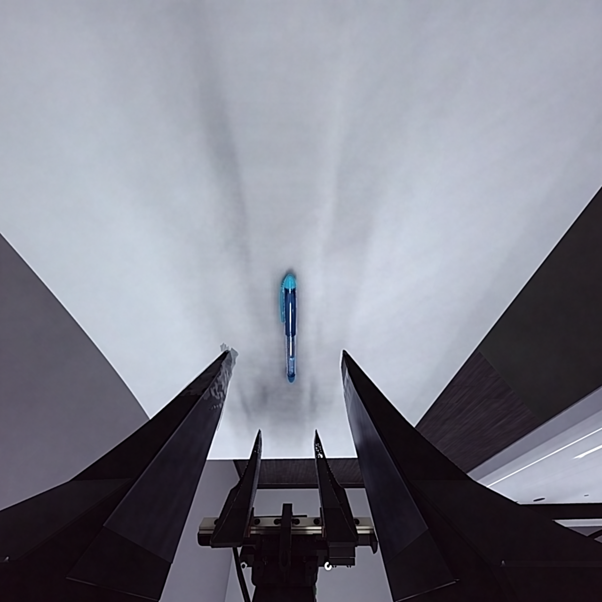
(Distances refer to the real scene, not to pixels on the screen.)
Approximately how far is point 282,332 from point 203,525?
204 millimetres

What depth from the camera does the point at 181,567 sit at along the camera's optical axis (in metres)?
1.081

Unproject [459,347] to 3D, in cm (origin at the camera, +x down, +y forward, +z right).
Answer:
(5.5, 22.7, 18.7)

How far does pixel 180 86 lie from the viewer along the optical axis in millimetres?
105

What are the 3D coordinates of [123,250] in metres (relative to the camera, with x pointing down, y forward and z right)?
(-0.041, 0.154, -0.142)

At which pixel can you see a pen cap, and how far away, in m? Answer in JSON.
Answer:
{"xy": [288, 315], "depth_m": 0.179}

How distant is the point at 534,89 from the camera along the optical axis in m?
0.108

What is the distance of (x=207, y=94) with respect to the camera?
107 millimetres

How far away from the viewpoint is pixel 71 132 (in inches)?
4.50

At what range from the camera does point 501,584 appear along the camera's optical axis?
0.029 meters

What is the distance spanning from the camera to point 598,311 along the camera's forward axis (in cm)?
26.8

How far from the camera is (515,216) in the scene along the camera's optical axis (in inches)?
5.73

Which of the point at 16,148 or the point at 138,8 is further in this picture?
the point at 16,148

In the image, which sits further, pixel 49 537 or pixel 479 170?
pixel 479 170

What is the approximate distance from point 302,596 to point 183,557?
1684 millimetres

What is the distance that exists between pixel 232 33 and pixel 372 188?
0.350ft

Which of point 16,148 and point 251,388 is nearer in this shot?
point 16,148

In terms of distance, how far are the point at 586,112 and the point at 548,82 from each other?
34 mm
